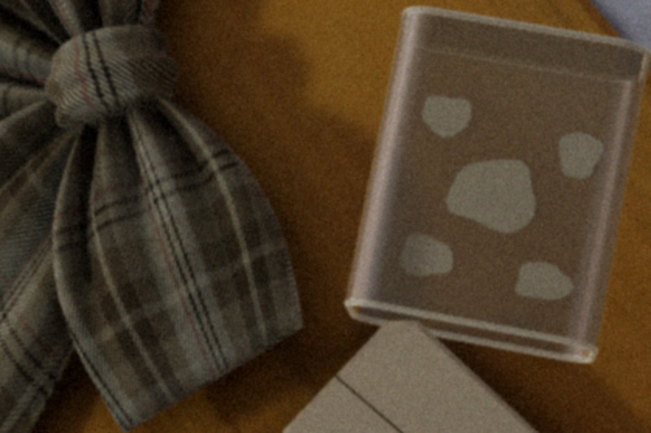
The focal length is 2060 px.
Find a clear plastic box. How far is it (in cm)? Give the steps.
Pixel: (518, 230)
Opposite edges: (468, 342), (526, 23)
Size in pixels = sqrt((526 - 468)^2 + (342 - 23)^2) = 324 px
Physical size: about 6.4 cm
Distance = focal length * physical size / size in pixels = 2060 * 6.4 / 324 = 40.7 cm
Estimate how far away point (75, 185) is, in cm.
39.2
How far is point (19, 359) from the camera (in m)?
0.403
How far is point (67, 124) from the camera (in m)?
0.398
